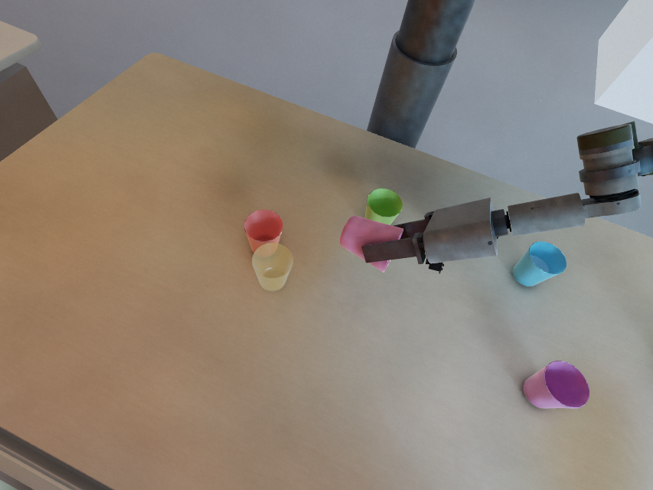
The red plastic cup at (265, 228) sits 0.789 metres from the camera.
From where the picture was taken, the yellow plastic cup at (276, 269) is about 0.771 metres away.
The camera depth at the blue plastic cup at (536, 269) is 0.765 metres.
By my estimate, the purple plastic cup at (565, 377) is 0.683 metres from the camera.
Between point (187, 148) and point (295, 359), the one lying at greater depth is point (187, 148).
Measured from the camera, point (8, 419) is 0.581 metres away.
By my estimate, point (163, 325) is 0.688 metres from the camera.
Of point (597, 184) and point (187, 373), the one nearer the lens is point (597, 184).
